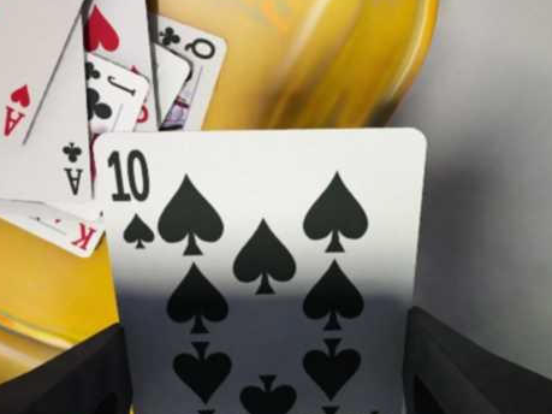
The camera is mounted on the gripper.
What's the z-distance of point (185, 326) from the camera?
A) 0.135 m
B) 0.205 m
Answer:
A)
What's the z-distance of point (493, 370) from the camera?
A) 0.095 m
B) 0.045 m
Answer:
A)
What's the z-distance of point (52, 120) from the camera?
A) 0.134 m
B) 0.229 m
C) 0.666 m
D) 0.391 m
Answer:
B)
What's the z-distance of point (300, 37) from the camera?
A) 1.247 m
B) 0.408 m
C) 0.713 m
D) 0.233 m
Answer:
D)
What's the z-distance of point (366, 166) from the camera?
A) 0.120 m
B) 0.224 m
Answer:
A)
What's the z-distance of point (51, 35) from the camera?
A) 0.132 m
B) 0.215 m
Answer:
B)
